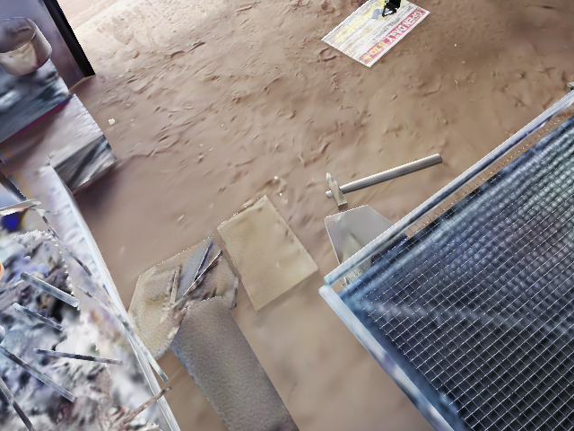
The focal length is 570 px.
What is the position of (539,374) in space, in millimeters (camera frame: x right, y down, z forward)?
(788, 497, 1809)

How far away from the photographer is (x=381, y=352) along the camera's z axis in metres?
1.85

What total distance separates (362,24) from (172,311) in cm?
166.9

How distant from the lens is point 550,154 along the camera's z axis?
7.319 ft

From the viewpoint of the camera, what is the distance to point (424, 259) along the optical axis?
2053mm

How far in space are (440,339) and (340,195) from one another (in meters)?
0.70

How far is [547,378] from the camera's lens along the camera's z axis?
70.92 inches

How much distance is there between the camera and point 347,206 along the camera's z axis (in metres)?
2.31

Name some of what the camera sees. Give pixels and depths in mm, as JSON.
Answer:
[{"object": "hollow cylinder", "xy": [24, 49], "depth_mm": 2282}, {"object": "printed sign", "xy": [361, 45], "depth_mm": 2768}, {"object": "hammer", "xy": [337, 197], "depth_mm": 2307}]

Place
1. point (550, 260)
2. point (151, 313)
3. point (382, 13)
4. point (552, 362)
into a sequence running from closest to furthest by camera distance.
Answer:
point (552, 362) → point (550, 260) → point (151, 313) → point (382, 13)

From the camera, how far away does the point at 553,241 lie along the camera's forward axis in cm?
204.1

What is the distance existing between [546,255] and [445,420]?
0.70 meters

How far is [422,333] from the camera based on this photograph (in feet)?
6.28

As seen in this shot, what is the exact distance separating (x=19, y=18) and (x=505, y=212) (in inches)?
82.88

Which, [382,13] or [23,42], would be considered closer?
[23,42]

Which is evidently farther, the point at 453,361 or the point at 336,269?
the point at 336,269

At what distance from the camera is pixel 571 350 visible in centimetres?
183.8

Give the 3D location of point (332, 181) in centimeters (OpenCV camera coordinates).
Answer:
(18.5, -13.7, 235.1)
